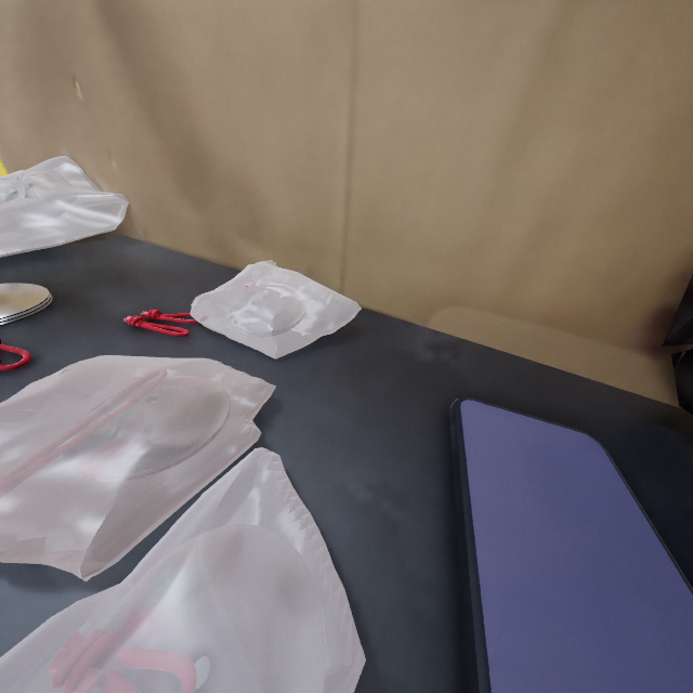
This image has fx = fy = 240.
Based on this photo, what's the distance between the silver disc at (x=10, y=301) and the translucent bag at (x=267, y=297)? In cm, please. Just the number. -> 15.2
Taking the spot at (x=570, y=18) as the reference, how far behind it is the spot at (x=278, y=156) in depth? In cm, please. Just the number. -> 7.1
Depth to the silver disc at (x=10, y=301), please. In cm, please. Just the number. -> 14.3
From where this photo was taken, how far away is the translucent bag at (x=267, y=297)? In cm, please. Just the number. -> 14.9
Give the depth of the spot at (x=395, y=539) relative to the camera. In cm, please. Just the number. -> 8.1
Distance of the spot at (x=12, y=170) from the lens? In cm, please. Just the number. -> 30.0
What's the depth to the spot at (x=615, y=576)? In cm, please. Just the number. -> 7.3
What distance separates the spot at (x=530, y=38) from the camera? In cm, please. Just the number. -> 10.3
